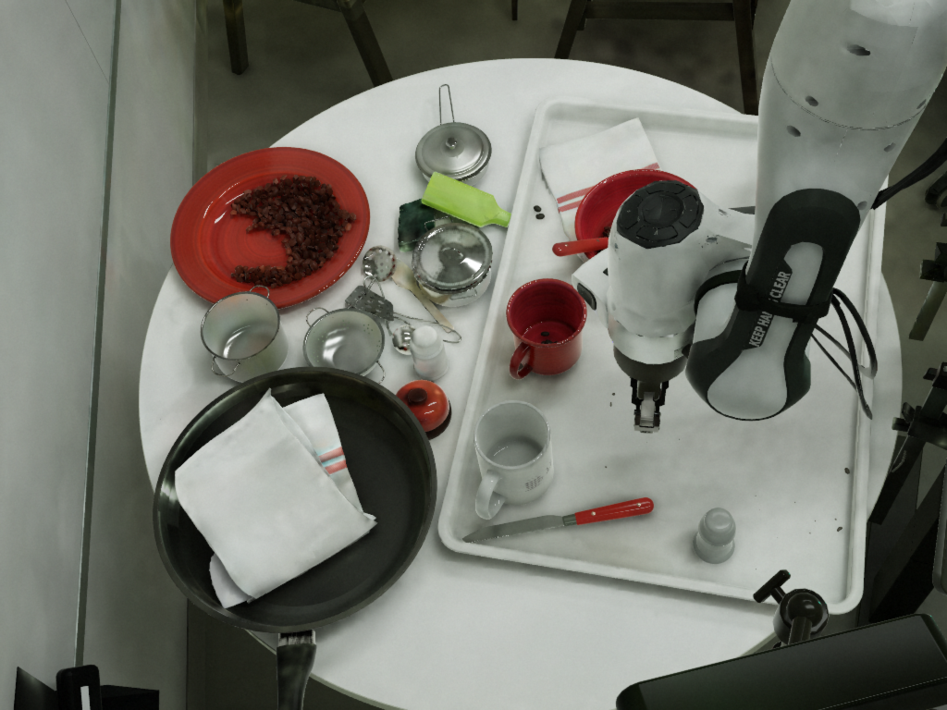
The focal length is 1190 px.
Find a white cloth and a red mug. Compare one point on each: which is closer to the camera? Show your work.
White cloth: pixel (276, 518), depth ≈ 126.7 cm
Red mug: pixel (544, 303), depth ≈ 139.9 cm
Compare the depths: 126.7 < 139.9
Closer to the camera: white cloth
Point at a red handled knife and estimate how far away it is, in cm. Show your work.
Pixel: (477, 536)
Opposite edges: (462, 538), (653, 504)
Size in pixels = √((653 - 462)² + (538 - 504)²) = 194 px
Physical size ≈ 21.1 cm
Distance from the camera = focal length × physical size / size in pixels = 1190 × 21.1 / 194 = 129.4 cm
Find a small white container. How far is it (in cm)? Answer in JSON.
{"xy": [435, 357], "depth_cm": 137.0}
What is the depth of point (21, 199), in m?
1.48
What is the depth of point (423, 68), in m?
2.66
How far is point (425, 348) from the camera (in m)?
1.36
